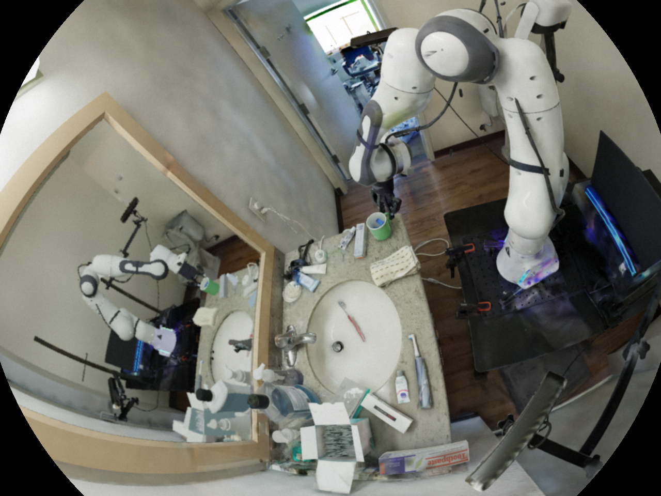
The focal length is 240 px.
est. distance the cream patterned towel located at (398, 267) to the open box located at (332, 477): 64.9 cm
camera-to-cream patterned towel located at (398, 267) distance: 76.5 cm
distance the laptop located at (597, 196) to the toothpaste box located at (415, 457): 98.0 cm
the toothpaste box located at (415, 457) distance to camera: 40.2 cm
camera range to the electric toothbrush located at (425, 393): 53.8 cm
